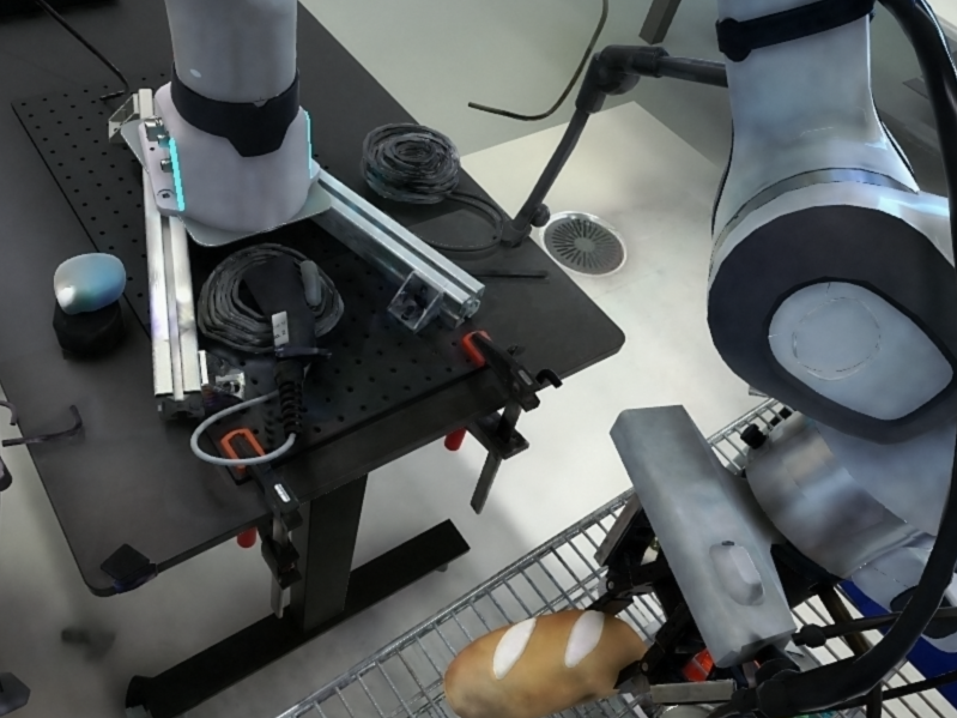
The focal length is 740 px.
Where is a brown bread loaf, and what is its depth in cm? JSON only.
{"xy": [561, 646], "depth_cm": 48.5}
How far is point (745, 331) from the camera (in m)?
0.313
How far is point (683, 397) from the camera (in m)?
1.784
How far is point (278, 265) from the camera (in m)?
0.746
